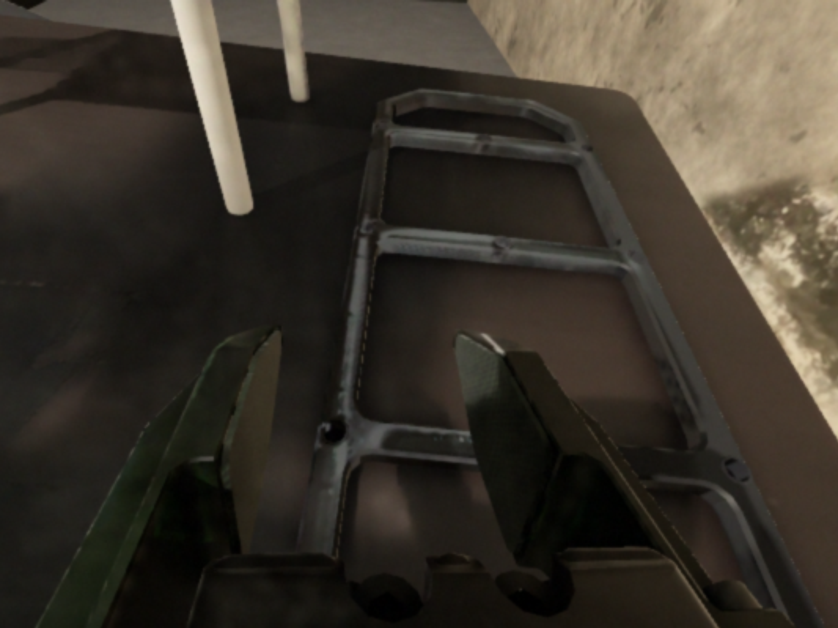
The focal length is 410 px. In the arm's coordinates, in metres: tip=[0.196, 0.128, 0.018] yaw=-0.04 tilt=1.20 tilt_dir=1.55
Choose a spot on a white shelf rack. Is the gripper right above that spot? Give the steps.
White shelf rack: at (225, 128)
Where the gripper would land: (363, 440)
Offset right in the picture ≈ -0.074 m
Offset up in the picture ≈ 0.153 m
Picture right, in the arm's axes = (cos(yaw), sin(yaw)) = (cos(-0.04), sin(-0.04)) = (0.999, -0.040)
Picture up, in the arm's axes = (-sin(yaw), cos(yaw)) = (0.040, 0.999)
Move = offset right × picture right + offset up × picture up = -0.074 × (0.999, -0.040) + 0.153 × (0.040, 0.999) = (-0.068, 0.156) m
Goal = tip + move = (0.196, 0.128) + (-0.068, 0.156) = (0.128, 0.284) m
Distance to move = √((-0.068)² + 0.156²) = 0.170 m
Lined up (within 0.02 m)? 0.170 ≥ 0.02, so no
